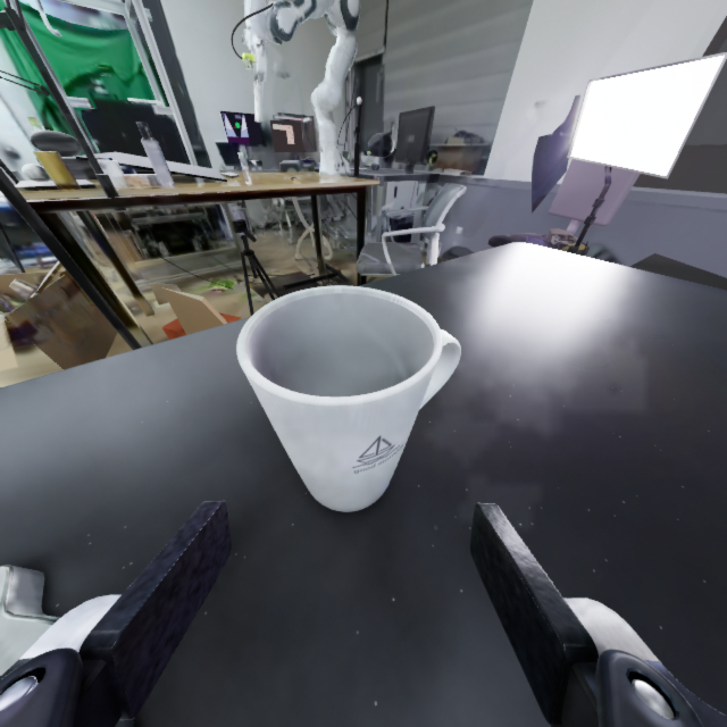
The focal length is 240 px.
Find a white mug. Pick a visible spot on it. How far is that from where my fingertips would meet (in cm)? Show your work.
Where the fingertips would meet: pixel (352, 496), depth: about 9.6 cm
White mug: pixel (327, 392), depth: about 17.7 cm
Ahead = object depth - fingertip depth = 17.7 - 9.6 = 8.1 cm
Right of the fingertips: about -2.2 cm
Down from the fingertips: about -3.2 cm
Total distance = sqrt(ahead^2 + right^2 + down^2) = sqrt(8.1^2 + (-2.2)^2 + (-3.2)^2) = 9.0 cm
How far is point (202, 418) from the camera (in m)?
0.214
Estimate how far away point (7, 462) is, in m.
0.181
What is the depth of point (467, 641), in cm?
11.8
